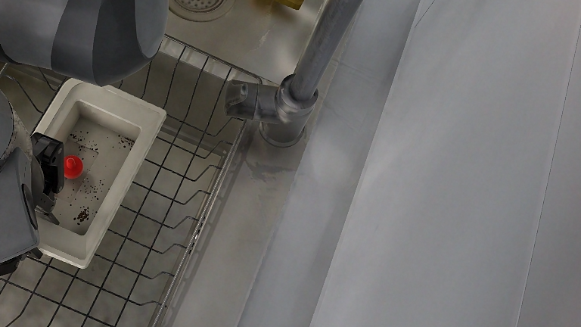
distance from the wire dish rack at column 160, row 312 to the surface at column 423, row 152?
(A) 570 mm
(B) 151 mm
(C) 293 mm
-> (C) 293 mm
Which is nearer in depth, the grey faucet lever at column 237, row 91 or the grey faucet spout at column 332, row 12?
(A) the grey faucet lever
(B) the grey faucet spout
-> (B) the grey faucet spout
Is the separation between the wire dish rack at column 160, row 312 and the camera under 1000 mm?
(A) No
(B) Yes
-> (B) Yes
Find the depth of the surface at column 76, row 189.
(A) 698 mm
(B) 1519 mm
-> (A) 698 mm
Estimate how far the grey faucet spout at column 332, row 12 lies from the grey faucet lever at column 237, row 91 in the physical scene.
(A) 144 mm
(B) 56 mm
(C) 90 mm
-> (A) 144 mm
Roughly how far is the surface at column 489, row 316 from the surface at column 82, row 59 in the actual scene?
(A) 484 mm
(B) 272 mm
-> (B) 272 mm
